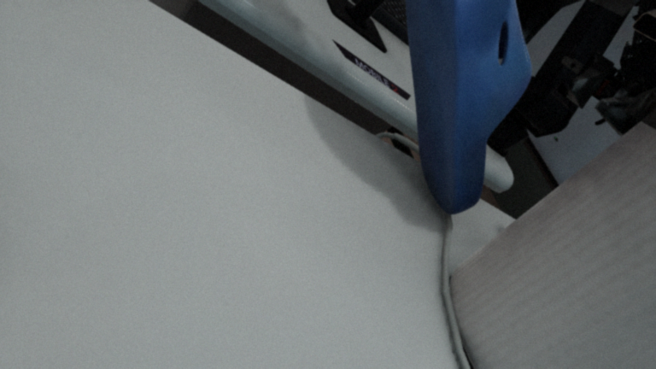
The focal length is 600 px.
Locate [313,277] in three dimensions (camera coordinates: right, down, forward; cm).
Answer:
(-0.9, 5.8, 37.6)

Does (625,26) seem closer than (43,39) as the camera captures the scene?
No

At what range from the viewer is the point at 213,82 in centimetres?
44.0

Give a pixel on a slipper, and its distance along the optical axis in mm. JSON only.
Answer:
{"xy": [466, 108], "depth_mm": 493}

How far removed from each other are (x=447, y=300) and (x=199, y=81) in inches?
10.06

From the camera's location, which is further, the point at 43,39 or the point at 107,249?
the point at 43,39

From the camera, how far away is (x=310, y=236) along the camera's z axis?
404mm

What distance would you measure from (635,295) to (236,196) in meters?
0.258

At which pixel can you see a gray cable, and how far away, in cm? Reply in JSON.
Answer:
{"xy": [446, 274], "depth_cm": 50.7}

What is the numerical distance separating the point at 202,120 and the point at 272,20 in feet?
0.876

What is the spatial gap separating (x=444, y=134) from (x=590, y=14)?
53.2cm

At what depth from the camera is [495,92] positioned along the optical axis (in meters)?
0.493

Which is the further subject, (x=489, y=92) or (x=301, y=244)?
(x=489, y=92)

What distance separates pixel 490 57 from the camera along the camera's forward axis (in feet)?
1.534

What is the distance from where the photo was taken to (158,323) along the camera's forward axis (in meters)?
0.267

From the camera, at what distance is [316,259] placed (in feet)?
1.285

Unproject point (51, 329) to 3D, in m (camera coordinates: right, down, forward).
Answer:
(-0.106, 0.055, 0.229)

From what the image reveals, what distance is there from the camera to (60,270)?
24.8 cm

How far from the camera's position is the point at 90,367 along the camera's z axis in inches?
9.09
